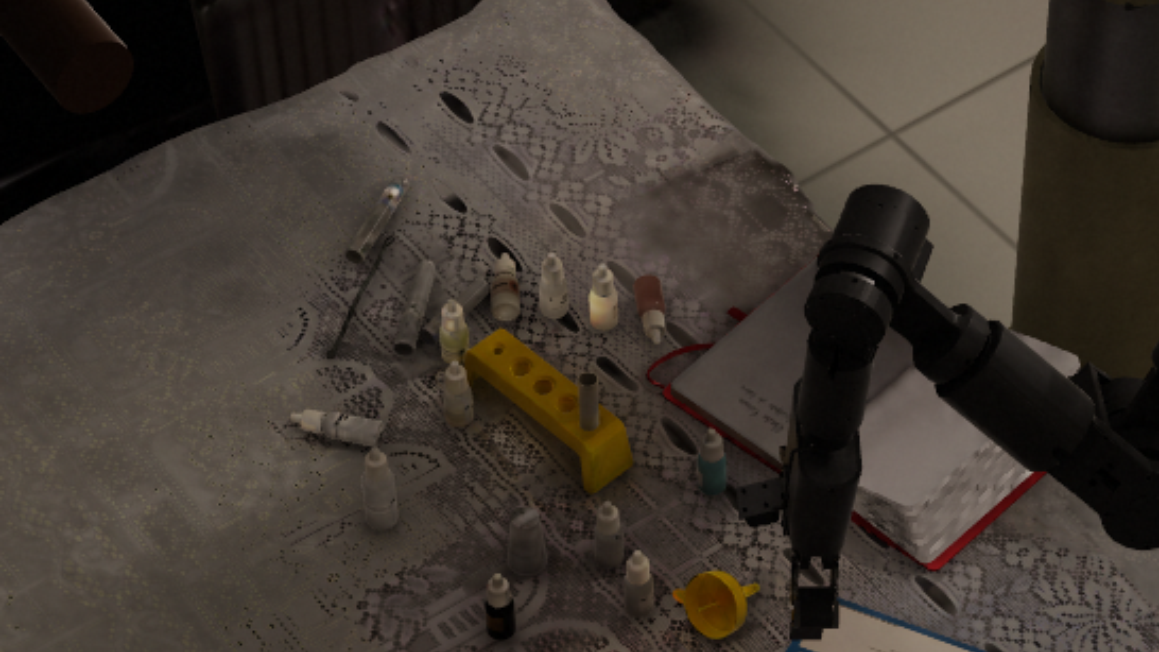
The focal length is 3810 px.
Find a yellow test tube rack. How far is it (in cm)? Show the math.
Position in the image: (504, 362)
Edge pixels: (477, 341), (621, 472)
Apparent size = sqrt((621 - 477)**2 + (472 - 341)**2) = 195 px
Physical size ~ 16.2 cm
Distance from the camera = focal length * physical size / apparent size = 3810 * 16.2 / 195 = 316.5 cm
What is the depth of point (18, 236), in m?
3.254
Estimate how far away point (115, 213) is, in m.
3.267
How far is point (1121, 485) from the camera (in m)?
2.653
